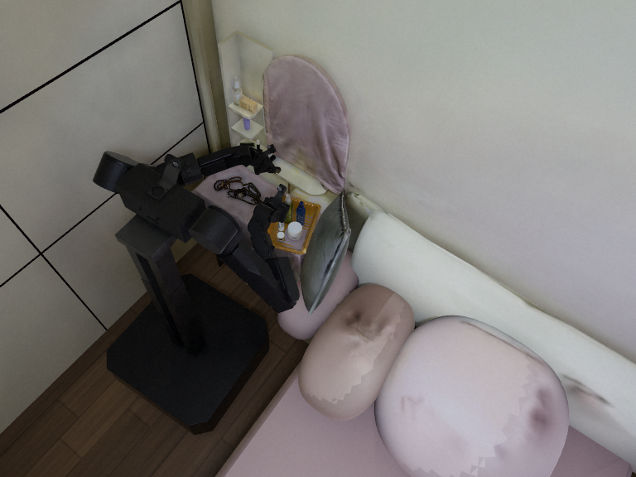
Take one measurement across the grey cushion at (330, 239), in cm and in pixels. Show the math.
True span ≈ 46.0 cm
Edge pixels: (304, 304), (345, 203)
Span in the image = √((345 - 304)² + (304 - 203)²) = 109 px
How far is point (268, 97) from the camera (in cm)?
195.2
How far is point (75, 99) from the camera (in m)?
1.63
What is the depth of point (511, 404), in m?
1.70
